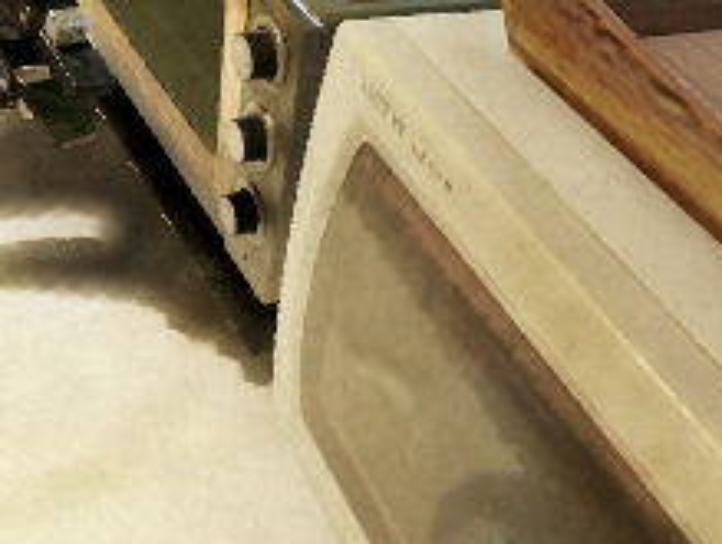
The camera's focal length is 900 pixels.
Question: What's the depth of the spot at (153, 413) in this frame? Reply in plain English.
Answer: Roughly 61.0 cm from the viewpoint.

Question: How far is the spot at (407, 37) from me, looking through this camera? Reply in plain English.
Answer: I'd say 40.6 cm.

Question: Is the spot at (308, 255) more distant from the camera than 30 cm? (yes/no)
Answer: yes

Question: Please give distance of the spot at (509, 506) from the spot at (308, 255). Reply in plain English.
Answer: About 17.8 cm apart.

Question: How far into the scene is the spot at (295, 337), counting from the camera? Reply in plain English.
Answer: Maybe 51.4 cm.

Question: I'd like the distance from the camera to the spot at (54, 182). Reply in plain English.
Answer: 76.3 cm, roughly.

